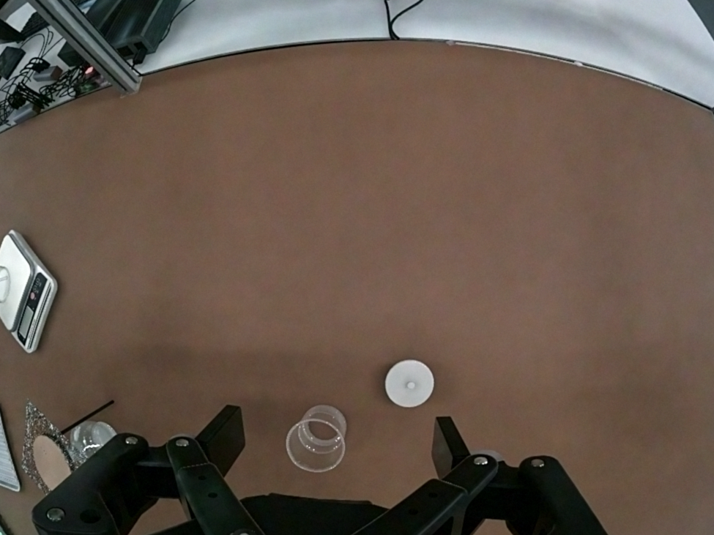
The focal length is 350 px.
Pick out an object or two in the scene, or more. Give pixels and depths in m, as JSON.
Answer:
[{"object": "white crucible lid", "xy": [408, 386], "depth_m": 0.336}, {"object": "silver electronic scale", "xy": [31, 297], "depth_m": 0.392}, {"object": "clear beaker", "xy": [323, 452], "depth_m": 0.345}]

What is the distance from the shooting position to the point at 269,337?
39.6cm

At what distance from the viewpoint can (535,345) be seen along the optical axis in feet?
1.254

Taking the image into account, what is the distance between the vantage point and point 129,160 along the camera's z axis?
44.3 cm

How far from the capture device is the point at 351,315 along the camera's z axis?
15.62 inches

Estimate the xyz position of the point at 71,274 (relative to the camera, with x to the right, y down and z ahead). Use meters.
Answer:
(-0.455, 0.012, 0.420)

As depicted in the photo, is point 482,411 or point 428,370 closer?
point 428,370

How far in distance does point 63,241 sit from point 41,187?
0.156 metres

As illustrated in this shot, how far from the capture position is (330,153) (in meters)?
0.428

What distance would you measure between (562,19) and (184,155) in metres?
0.725

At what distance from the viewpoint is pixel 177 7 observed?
50.0 cm

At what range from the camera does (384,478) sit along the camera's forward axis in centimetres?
36.5

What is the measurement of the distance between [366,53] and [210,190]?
306mm

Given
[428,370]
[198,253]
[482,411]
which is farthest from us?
[198,253]

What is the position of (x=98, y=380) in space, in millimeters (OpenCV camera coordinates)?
(-383, 169, 394)

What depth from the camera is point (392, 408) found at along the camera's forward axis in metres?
0.379

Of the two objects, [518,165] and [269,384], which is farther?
[518,165]

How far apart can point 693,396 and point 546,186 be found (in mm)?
449
